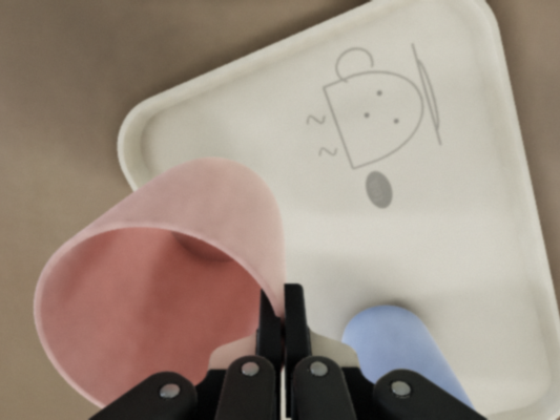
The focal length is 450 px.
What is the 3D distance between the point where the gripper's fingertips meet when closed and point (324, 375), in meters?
0.049

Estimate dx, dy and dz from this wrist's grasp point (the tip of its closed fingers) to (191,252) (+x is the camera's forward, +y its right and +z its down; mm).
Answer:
(79, -46, -11)

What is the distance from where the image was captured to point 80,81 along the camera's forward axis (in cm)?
25.9

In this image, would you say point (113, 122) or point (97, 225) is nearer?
point (97, 225)

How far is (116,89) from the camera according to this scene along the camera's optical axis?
0.852ft

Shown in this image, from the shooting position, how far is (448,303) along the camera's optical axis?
0.299 meters

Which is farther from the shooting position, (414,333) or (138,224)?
(414,333)

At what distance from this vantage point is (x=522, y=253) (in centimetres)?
27.8

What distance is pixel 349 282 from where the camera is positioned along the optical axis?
11.72 inches

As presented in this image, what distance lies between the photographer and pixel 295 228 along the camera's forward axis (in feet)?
0.932

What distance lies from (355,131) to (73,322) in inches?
6.82

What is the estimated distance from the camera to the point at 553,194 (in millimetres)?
266

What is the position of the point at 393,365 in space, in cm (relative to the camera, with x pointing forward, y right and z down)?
(23.6, 5.9, 8.1)

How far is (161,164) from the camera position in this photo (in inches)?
10.75

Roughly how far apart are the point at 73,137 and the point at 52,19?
0.215ft

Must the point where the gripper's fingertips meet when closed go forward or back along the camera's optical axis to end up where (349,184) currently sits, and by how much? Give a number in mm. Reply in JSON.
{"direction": "forward", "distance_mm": 115}

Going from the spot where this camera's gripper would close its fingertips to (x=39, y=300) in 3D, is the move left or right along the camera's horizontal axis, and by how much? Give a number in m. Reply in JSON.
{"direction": "left", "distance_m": 0.074}

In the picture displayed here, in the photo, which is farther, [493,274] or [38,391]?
[38,391]

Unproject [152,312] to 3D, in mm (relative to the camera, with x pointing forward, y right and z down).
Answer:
(195, -55, 44)

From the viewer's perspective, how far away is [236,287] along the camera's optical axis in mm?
218

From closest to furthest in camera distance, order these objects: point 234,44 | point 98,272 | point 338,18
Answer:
point 98,272
point 338,18
point 234,44

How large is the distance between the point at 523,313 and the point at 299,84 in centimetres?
20.6

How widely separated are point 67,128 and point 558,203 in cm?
29.4

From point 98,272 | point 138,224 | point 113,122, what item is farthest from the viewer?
point 113,122

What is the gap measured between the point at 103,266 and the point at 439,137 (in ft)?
0.613

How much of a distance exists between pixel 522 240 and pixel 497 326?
65mm

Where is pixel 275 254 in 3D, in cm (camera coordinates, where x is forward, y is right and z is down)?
(15.3, -0.1, 1.5)
